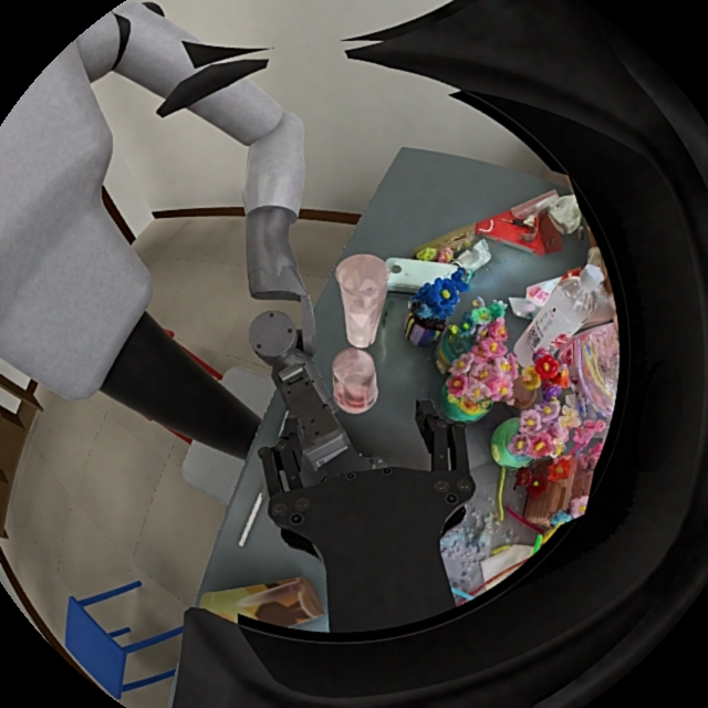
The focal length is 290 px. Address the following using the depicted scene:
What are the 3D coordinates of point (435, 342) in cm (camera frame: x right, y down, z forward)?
(13.0, -1.9, 45.2)

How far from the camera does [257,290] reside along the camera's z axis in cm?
33.7

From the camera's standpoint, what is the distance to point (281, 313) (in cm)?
33.4

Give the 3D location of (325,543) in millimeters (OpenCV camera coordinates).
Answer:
(-11, 71, 93)

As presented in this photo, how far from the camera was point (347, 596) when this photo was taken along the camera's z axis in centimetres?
7.3

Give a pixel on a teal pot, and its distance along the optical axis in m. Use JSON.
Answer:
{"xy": [490, 374], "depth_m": 0.329}

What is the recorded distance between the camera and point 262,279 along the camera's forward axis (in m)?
0.332

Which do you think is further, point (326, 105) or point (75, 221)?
point (326, 105)

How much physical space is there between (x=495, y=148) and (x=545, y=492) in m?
1.516

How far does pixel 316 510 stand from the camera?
106 millimetres

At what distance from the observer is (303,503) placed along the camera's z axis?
0.109 metres

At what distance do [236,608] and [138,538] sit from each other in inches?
48.84

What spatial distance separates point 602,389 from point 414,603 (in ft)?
1.374

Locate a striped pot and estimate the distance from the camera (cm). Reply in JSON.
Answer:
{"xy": [441, 294], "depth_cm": 35.0}

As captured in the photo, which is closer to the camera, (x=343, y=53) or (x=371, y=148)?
(x=343, y=53)

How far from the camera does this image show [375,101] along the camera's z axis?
1.061m

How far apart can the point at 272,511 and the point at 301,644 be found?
0.370 ft

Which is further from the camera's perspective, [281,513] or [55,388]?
[55,388]

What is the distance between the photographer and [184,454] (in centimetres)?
112.5

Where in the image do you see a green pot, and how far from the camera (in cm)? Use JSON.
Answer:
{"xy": [527, 444], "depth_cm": 30.4}
